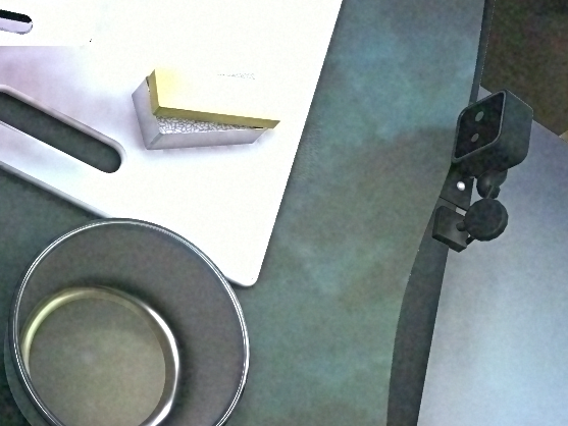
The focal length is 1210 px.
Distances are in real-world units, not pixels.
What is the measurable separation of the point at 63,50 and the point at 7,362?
0.193 meters

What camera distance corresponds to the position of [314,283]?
2.296 feet

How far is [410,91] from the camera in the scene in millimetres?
796

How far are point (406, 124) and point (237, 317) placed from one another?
232 millimetres

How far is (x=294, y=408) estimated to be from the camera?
661 millimetres

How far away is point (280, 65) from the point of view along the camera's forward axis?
2.437ft

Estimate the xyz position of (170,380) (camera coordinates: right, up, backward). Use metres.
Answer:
(-0.059, -0.087, -0.631)

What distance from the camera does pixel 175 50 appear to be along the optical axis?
70.9 cm

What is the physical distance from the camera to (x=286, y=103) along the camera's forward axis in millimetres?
733

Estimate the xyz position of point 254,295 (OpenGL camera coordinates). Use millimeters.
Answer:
(-17, -46, -677)

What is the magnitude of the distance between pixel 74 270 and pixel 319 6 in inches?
10.27

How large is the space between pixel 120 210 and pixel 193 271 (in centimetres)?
6.1

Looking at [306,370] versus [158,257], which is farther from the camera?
[306,370]

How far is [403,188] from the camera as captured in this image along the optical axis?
2.494 ft

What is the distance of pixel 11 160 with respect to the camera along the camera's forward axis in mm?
632

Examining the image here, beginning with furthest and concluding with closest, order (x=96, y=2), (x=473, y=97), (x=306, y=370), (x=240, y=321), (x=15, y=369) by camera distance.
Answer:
(x=473, y=97)
(x=306, y=370)
(x=240, y=321)
(x=15, y=369)
(x=96, y=2)

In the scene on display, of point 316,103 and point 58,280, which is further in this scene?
point 316,103
